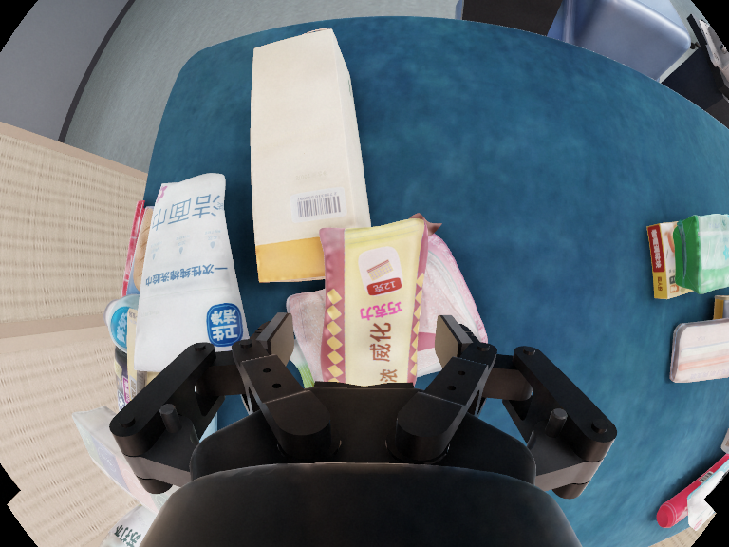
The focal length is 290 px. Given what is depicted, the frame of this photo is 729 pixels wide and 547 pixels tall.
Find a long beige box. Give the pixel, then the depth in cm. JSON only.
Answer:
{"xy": [326, 158], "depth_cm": 18.1}

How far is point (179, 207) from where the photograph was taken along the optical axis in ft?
0.712

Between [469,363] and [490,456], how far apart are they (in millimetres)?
35

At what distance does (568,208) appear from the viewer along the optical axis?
21.7 centimetres

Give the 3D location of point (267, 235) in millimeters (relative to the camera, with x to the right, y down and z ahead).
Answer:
(-65, -26, 187)

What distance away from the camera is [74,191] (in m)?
0.644

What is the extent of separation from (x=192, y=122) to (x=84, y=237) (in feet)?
2.836

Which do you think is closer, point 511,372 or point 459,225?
point 511,372

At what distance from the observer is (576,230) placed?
21.6cm

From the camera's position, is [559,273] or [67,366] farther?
[67,366]

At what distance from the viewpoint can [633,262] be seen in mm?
202

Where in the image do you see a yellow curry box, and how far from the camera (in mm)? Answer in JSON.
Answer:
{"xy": [663, 258], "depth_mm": 176}

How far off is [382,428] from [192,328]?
18.0 cm

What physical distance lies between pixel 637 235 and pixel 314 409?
324 mm

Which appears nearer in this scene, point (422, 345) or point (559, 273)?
point (422, 345)

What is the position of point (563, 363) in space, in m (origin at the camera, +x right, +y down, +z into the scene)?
(0.181, 0.081, 0.216)

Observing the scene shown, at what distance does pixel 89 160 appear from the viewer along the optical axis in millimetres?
704

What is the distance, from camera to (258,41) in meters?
0.278

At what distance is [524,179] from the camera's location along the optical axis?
0.225 meters
